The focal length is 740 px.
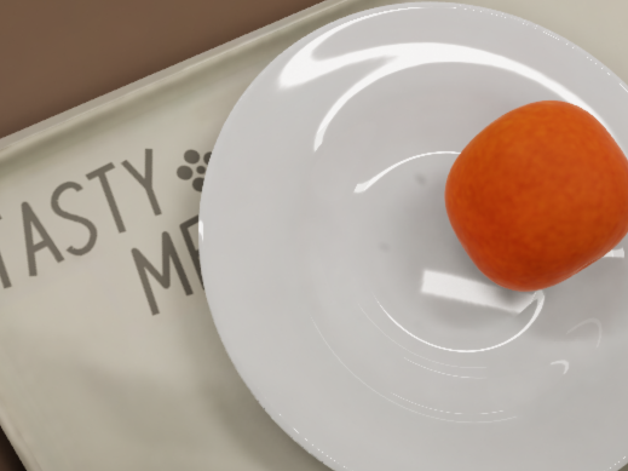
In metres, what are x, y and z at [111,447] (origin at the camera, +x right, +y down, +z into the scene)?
(-0.077, 0.082, 0.291)

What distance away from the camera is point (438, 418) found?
0.29m

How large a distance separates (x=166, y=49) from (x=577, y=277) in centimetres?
21.4

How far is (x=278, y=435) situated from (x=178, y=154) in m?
0.13

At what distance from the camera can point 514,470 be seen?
0.915 ft

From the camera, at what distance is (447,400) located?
0.966 feet

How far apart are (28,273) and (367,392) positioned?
5.61 inches

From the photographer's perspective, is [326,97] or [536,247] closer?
[536,247]

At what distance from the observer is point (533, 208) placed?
26.5cm

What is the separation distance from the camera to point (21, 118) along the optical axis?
0.34 meters

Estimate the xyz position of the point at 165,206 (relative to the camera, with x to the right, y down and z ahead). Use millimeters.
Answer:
(-62, -11, 326)

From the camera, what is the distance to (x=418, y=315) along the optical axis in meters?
0.32

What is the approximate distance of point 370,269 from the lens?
32.0 centimetres

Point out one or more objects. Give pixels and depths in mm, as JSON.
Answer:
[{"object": "orange", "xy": [503, 196], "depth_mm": 272}]

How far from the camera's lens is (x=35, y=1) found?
35.4 centimetres

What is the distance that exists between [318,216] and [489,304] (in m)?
0.08
